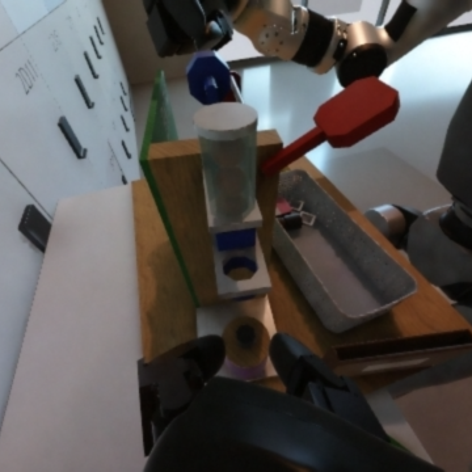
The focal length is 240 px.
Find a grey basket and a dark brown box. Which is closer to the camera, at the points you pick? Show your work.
Grey basket: at (331, 268), depth ≈ 34.7 cm
Dark brown box: at (407, 357), depth ≈ 21.6 cm
Compare the depths: 21.6 < 34.7
Answer: dark brown box
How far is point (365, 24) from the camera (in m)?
0.343
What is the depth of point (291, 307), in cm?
31.5
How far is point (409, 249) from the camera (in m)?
0.451
